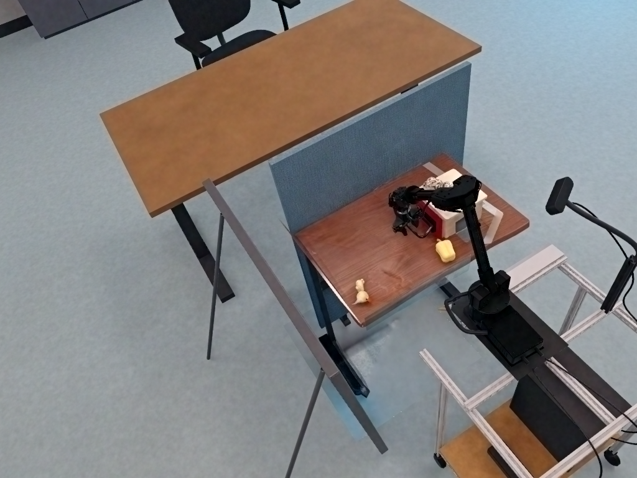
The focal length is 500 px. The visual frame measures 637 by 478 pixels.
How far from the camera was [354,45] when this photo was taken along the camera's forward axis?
7.372ft

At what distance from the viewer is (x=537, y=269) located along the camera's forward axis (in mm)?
1378

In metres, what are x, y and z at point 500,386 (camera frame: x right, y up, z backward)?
(0.434, -0.352, -1.198)

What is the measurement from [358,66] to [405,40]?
0.261 metres

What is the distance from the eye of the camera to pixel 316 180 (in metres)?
1.511

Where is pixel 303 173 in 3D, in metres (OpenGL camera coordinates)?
(-0.043, 0.190, -1.467)

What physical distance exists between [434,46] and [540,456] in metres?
1.620

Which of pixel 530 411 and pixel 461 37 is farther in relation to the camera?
pixel 461 37

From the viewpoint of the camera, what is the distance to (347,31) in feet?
7.648

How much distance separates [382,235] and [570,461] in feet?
2.497

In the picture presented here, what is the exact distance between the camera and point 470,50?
2.082 metres

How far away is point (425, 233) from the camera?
1.475 m

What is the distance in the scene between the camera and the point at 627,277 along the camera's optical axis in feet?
3.817

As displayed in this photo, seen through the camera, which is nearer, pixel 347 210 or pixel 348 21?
pixel 347 210

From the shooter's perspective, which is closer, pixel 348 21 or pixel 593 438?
pixel 593 438

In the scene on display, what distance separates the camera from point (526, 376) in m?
1.470

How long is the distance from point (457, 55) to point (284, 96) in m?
0.733
